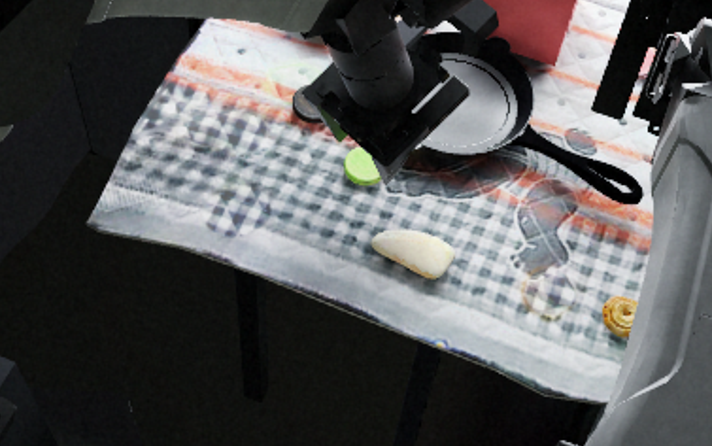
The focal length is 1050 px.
distance camera to the point at (306,231) (m)	0.947
the cream colored wedge at (408,246) observed depth (m)	0.927
camera range to the point at (529,87) (m)	1.022
